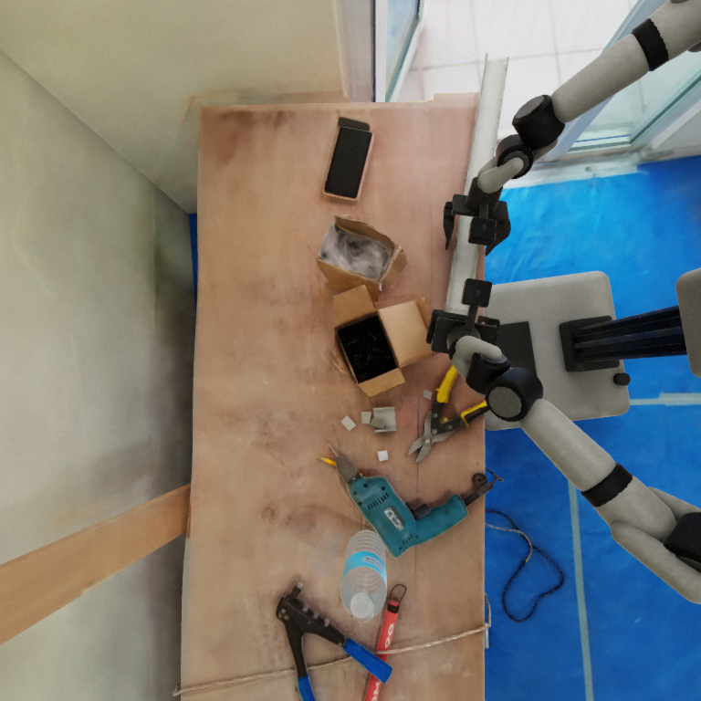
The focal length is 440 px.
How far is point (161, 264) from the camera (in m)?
1.435
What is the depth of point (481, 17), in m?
1.737
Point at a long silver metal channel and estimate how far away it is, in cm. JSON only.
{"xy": [480, 141], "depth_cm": 95.0}
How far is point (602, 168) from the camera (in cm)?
163.3
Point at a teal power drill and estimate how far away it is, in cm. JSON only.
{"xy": [390, 527], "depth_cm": 84.4}
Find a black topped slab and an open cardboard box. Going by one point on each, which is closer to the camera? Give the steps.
Black topped slab: at (347, 142), depth: about 95.0 cm
Open cardboard box: at (407, 337), depth: about 85.9 cm
Compare the depths: 85.9 < 95.0
Closer: open cardboard box
